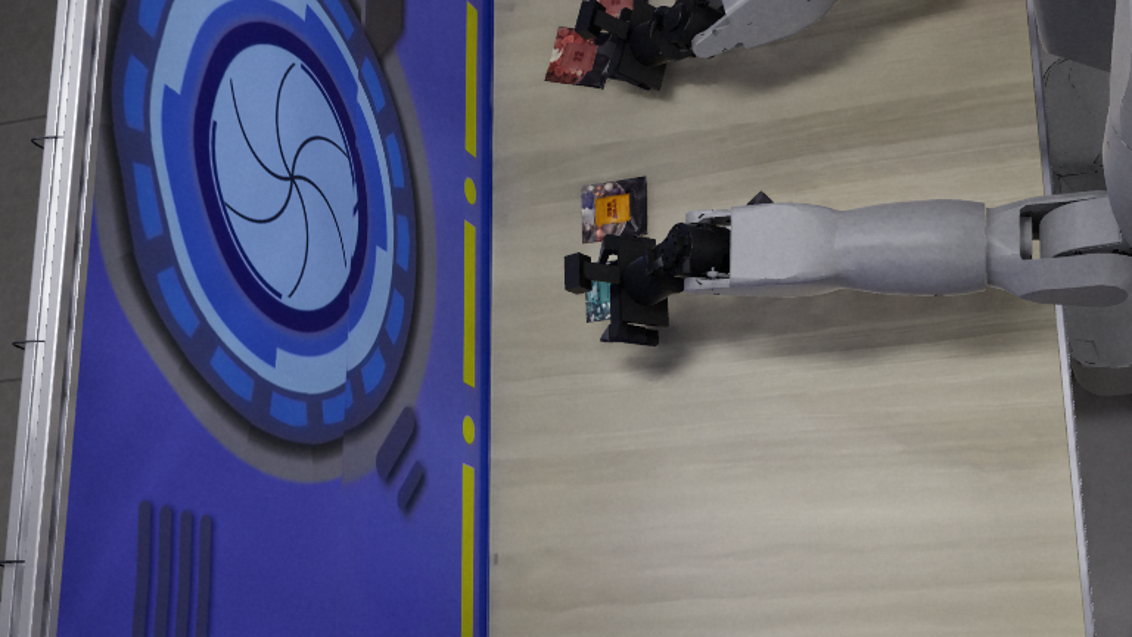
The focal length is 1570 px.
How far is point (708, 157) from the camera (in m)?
2.045
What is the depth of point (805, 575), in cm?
185.9
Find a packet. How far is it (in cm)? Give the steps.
Location: (630, 196)
Edges: (582, 214), (646, 205)
Apparent size = √((646 − 582)² + (214 − 205)²) = 65 px
True size ≈ 9.0 cm
Distance = focal length × true size ÷ apparent size = 1570 × 9.0 ÷ 65 = 217.4 cm
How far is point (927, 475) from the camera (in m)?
1.837
